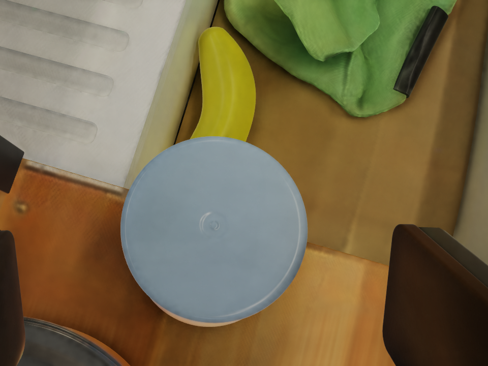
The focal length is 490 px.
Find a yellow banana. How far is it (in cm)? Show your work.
Pixel: (220, 53)
Edge pixels: (201, 82), (255, 87)
Span in pixels = sqrt((255 - 201)^2 + (87 - 82)^2) = 54 px
True span ≈ 2.8 cm
Depth = focal length * true span / span in pixels = 490 * 2.8 / 54 = 25.4 cm
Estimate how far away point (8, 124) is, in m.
0.174
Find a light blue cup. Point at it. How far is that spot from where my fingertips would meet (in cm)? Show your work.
Where the fingertips would meet: at (204, 273), depth ≈ 8.5 cm
Light blue cup: at (220, 212), depth ≈ 9.8 cm
Ahead = object depth - fingertip depth = 9.8 - 8.5 = 1.3 cm
Right of the fingertips ≈ 0.3 cm
Down from the fingertips ≈ -1.0 cm
Straight-line distance = sqrt(ahead^2 + right^2 + down^2) = sqrt(1.3^2 + 0.3^2 + (-1.0)^2) = 1.7 cm
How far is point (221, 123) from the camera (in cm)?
24.7
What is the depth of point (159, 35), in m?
0.180
